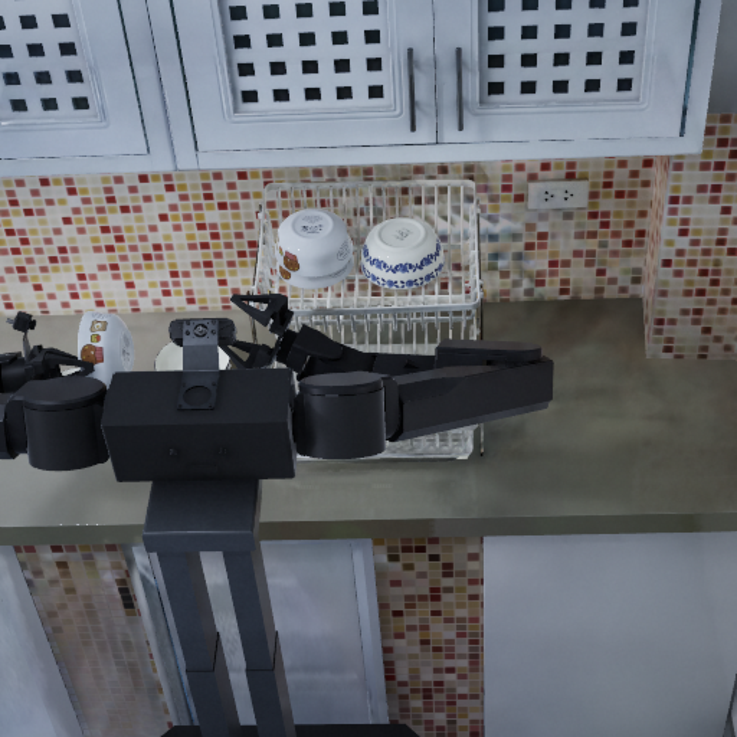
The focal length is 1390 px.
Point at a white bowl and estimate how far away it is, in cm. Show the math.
Location: (313, 255)
Edge pixels: (276, 242), (352, 242)
Apparent size = 352 - 276 = 76 px
Real size ≈ 13.7 cm
Distance = focal length · real size / apparent size = 1390 · 13.7 / 76 = 250.6 cm
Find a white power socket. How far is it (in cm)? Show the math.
Location: (554, 197)
Edge pixels: (528, 194), (588, 192)
Apparent size = √((588 - 528)² + (194 - 192)²) = 60 px
Real size ≈ 11.8 cm
Distance = focal length · real size / apparent size = 1390 · 11.8 / 60 = 273.4 cm
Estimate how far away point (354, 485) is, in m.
2.62
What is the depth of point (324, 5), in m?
2.15
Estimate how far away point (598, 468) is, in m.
2.61
